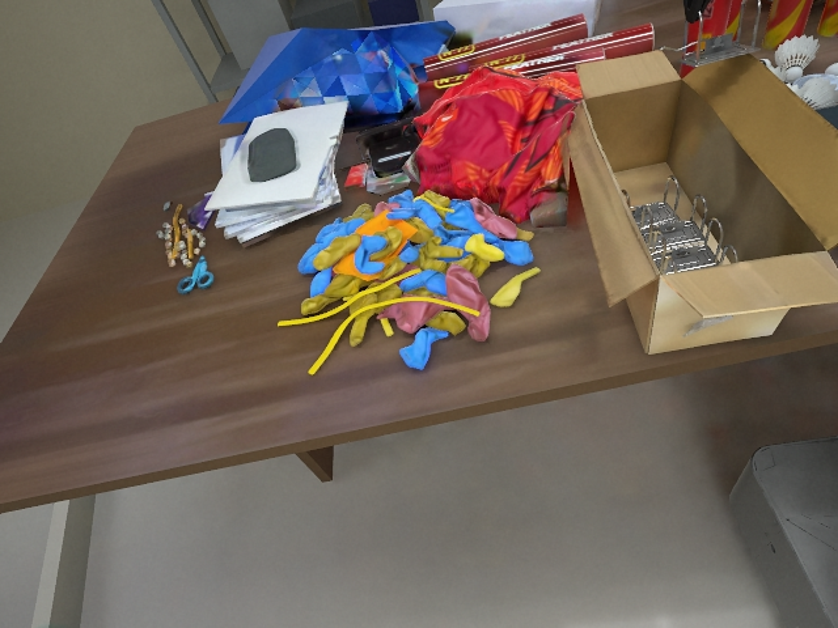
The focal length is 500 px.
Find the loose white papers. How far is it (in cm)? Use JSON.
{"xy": [293, 192], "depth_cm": 90.5}
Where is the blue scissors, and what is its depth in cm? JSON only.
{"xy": [200, 266], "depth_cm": 93.0}
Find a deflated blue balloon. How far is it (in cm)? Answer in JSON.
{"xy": [437, 280], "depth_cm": 72.4}
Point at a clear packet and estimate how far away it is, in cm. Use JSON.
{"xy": [400, 183], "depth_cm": 95.8}
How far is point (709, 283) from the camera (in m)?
0.472
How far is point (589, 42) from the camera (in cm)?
102.6
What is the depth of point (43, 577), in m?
1.314
